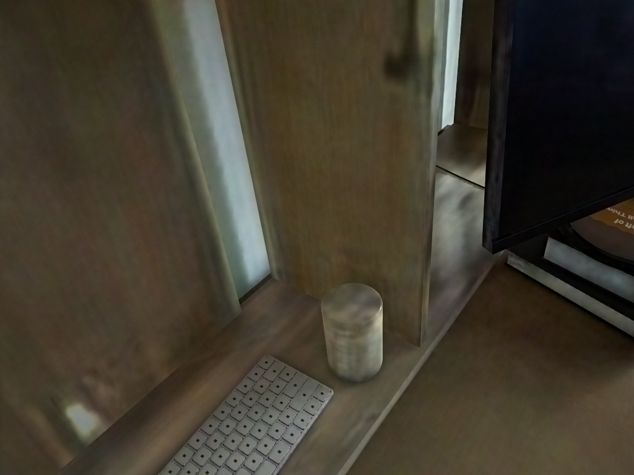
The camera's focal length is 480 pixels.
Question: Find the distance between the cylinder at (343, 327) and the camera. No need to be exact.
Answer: 49 centimetres.

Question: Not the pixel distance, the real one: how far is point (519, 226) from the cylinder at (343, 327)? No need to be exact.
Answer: 21 centimetres.

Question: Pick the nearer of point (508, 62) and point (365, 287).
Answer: Point (508, 62).

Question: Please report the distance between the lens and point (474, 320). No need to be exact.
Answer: 63 centimetres.

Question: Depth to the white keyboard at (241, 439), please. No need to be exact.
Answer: 49 centimetres.

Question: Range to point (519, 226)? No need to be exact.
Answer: 49 centimetres.

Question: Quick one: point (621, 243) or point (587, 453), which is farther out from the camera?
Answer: Point (621, 243).

